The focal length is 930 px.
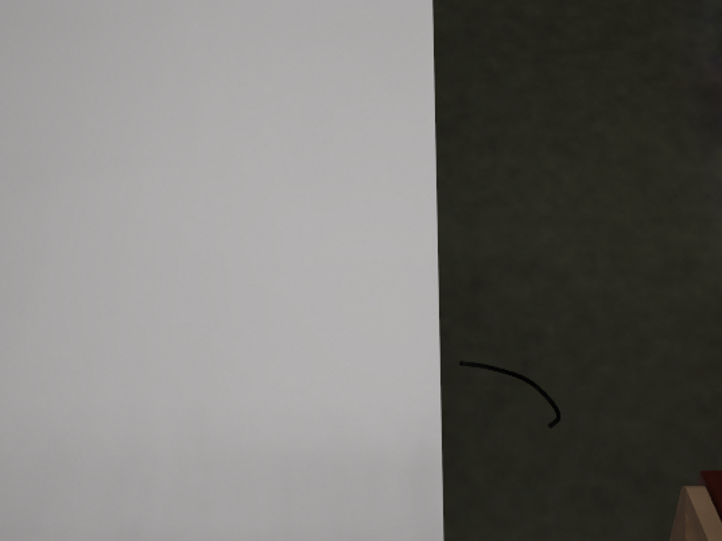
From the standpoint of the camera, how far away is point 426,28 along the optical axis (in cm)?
35.9

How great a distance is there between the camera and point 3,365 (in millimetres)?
300

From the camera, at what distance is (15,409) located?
0.294 metres

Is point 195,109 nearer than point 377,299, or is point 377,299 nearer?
point 377,299

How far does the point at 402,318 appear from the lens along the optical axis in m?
0.309

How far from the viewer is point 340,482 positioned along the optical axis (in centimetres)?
28.6

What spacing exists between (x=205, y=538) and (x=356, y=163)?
13.9 cm

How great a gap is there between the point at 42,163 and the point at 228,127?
67 mm

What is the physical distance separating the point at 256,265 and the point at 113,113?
0.268 ft

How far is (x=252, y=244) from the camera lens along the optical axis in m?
0.319

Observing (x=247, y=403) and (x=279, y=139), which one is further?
(x=279, y=139)

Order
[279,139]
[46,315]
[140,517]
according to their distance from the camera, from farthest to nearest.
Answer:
[279,139] → [46,315] → [140,517]

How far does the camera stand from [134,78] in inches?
13.66

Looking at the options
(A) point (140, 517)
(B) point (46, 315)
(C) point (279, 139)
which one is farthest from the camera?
(C) point (279, 139)

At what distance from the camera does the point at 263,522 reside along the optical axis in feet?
0.920

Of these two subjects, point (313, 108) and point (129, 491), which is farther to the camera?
point (313, 108)

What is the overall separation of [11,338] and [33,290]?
0.058 feet

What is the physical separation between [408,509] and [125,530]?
8.5 cm

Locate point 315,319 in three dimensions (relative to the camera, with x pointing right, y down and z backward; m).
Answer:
(-0.015, 0.016, -0.308)

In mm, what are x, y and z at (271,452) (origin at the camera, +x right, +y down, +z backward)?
(-28, 57, -289)

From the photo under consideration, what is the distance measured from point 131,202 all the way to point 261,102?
0.199 ft

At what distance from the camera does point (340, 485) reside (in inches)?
11.24

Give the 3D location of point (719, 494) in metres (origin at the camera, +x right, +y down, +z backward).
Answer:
(0.034, 0.021, -0.087)
